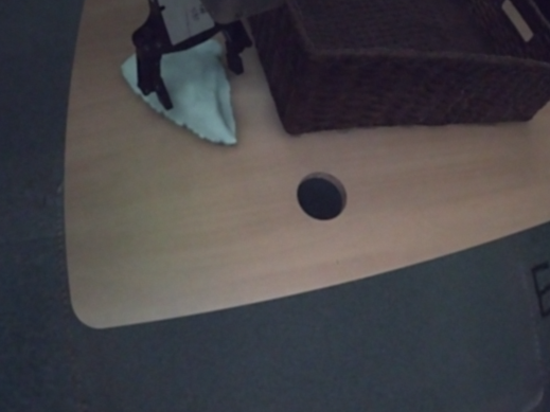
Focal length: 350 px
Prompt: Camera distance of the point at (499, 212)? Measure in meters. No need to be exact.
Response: ~0.35 meters

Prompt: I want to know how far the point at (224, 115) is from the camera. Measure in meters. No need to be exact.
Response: ~0.34 meters

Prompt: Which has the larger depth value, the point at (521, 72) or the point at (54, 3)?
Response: The point at (54, 3)

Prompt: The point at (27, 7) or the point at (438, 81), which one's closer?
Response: The point at (438, 81)

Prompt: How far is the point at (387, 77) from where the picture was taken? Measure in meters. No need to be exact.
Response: ~0.27 meters

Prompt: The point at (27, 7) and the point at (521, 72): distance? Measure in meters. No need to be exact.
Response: ~1.79 meters

